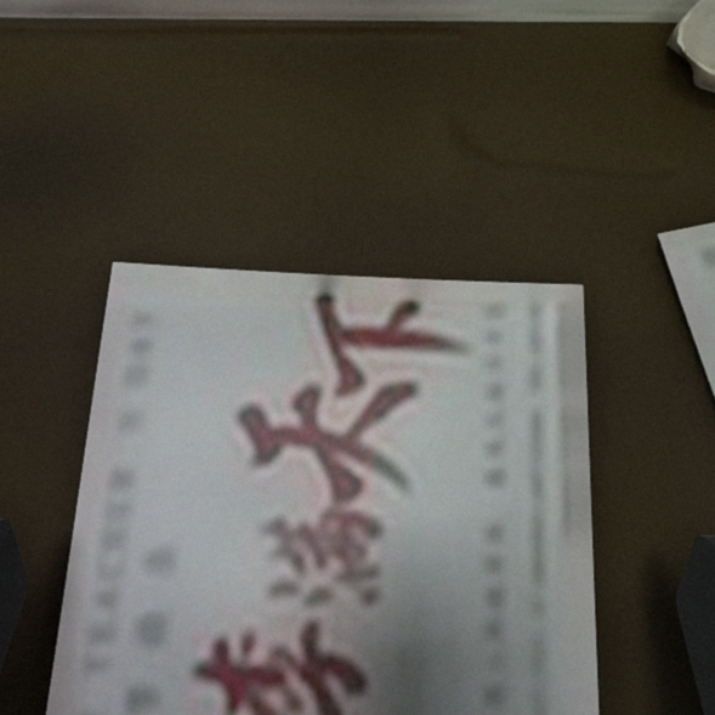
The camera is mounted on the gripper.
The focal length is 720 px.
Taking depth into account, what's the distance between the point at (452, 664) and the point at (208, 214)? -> 9.6cm
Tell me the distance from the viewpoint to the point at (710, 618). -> 9.8cm
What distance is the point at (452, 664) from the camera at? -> 12.2cm
